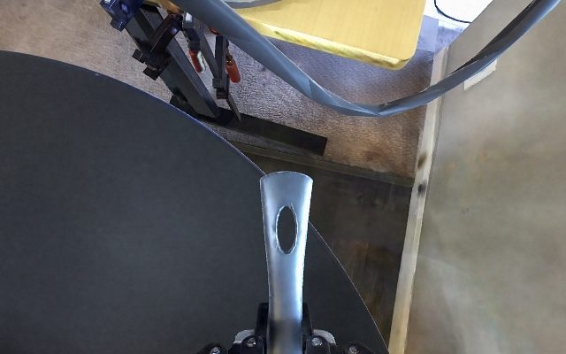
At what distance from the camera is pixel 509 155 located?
0.597 m

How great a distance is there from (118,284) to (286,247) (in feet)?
0.556

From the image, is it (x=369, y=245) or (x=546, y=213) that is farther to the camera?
(x=369, y=245)

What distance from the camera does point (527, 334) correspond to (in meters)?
0.467

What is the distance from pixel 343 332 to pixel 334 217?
2.566 ft

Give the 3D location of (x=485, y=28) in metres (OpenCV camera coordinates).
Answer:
(0.692, -0.507, 0.806)

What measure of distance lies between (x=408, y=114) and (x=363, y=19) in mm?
867

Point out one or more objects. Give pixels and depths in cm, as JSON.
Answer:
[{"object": "frying pan", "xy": [284, 276], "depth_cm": 14.4}]

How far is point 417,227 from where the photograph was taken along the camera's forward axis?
906mm

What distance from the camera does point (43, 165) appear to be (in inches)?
9.85

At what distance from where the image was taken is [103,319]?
227 millimetres

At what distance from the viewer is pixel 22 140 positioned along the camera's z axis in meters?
0.254

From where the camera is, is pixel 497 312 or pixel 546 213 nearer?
pixel 546 213

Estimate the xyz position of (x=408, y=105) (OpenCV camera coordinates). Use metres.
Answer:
(0.046, -0.026, 0.086)

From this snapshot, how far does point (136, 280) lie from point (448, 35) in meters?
1.491

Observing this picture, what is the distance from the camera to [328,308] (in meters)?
0.229

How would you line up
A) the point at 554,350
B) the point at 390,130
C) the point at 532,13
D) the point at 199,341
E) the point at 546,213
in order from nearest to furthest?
the point at 532,13, the point at 199,341, the point at 554,350, the point at 546,213, the point at 390,130

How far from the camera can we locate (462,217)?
0.702 metres
